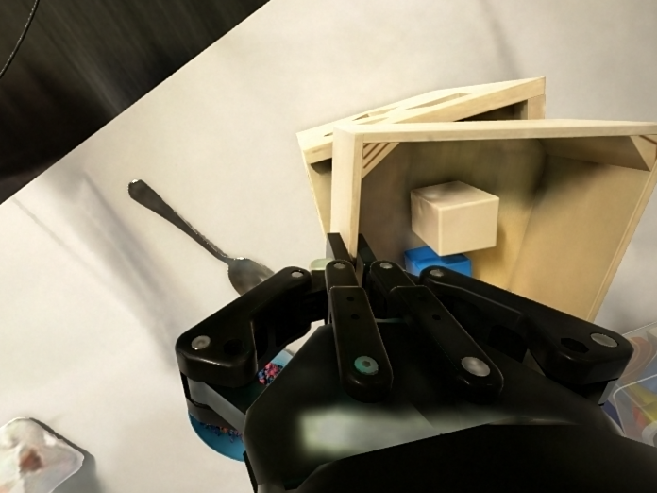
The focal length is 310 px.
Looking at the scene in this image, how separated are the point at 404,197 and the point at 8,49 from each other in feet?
5.615

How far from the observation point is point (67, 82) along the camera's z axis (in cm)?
108.1

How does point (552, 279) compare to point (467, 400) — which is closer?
point (467, 400)

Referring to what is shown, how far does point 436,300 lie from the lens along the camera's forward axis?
10.2 centimetres

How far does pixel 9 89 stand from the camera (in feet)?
3.456

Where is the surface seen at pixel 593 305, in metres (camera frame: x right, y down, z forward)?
(0.132, 0.030, 0.182)

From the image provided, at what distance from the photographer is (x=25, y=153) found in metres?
1.155

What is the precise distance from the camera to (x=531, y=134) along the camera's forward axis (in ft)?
0.454

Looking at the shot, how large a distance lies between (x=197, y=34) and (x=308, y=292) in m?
1.382

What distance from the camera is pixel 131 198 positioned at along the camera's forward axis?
31.3cm

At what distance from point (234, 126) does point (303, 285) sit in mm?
247

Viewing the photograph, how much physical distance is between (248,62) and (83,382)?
500 millimetres

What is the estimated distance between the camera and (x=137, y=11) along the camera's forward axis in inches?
40.72

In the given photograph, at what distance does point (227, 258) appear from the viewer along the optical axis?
350 millimetres

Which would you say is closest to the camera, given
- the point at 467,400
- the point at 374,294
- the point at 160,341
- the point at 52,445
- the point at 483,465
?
the point at 483,465

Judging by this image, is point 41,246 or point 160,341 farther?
point 160,341

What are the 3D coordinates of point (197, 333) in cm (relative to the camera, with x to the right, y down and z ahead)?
(-4.0, 2.6, 8.5)
